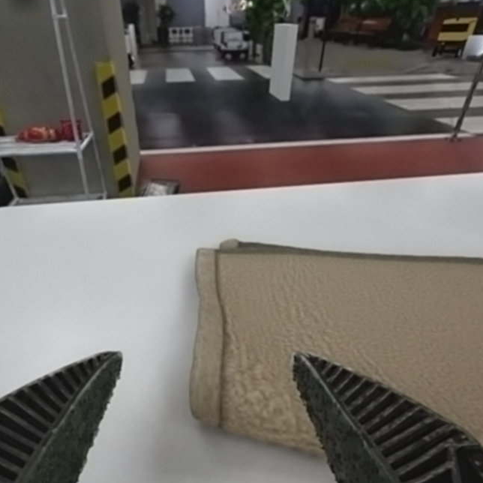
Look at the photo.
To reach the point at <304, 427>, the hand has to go right.
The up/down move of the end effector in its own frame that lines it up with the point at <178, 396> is 61 mm down.
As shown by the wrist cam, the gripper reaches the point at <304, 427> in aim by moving down.
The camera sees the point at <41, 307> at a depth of 246 mm.
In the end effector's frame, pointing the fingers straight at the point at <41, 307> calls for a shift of 123 mm left and 42 mm down.
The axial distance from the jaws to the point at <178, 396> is 40 mm.
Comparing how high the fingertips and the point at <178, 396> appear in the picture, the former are higher.
